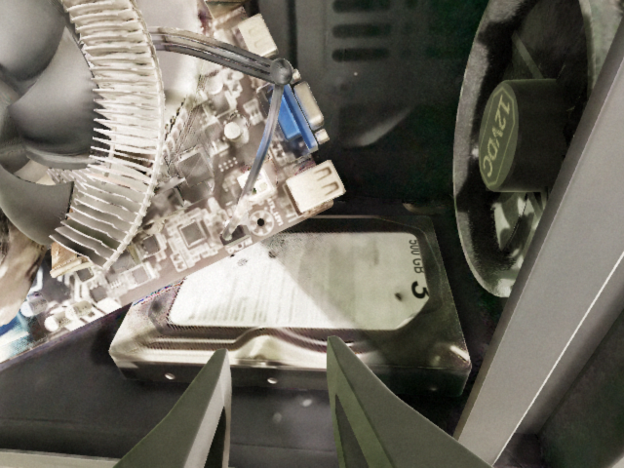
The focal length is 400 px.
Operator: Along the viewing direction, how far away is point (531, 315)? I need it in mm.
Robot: Approximately 86 mm
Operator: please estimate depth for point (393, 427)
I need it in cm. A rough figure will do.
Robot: Approximately 7 cm
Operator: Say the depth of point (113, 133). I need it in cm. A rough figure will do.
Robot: Approximately 10 cm
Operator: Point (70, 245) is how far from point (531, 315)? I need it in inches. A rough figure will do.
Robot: Approximately 5 in
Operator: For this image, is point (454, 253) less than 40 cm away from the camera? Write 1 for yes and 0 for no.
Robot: 1
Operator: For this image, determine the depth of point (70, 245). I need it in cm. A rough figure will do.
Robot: Approximately 11 cm
